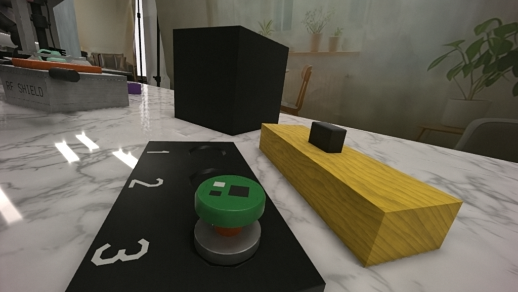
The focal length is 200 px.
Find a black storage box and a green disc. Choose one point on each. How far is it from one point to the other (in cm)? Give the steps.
Black storage box: pixel (248, 92), depth ~ 29.7 cm
Green disc: pixel (223, 209), depth ~ 7.7 cm
Gap in the image plane ~ 10.4 cm
Depth gap = 29.7 - 7.7 = 22.0 cm
Total distance = sqrt(gap in the image plane**2 + depth gap**2) = sqrt(10.4**2 + 22.0**2) = 24.3 cm
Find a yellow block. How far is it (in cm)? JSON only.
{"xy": [371, 194], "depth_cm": 10.3}
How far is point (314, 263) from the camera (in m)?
0.099
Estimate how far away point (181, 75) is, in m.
0.330
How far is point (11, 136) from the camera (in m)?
0.203
